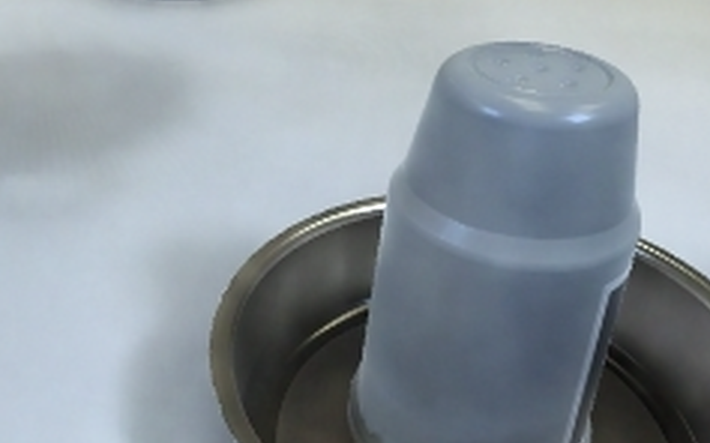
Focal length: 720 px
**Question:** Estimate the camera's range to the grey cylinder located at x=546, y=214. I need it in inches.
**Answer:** 3.7 inches

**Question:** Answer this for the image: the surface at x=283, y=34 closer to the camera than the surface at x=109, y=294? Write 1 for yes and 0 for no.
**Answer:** 0

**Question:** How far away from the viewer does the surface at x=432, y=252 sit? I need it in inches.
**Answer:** 3.9 inches

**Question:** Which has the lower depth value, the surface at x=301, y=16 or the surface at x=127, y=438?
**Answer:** The surface at x=127, y=438

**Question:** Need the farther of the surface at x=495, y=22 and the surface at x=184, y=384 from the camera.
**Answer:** The surface at x=495, y=22

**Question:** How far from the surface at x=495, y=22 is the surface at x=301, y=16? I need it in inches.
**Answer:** 3.9 inches

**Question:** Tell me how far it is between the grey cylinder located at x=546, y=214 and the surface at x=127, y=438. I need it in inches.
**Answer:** 3.5 inches

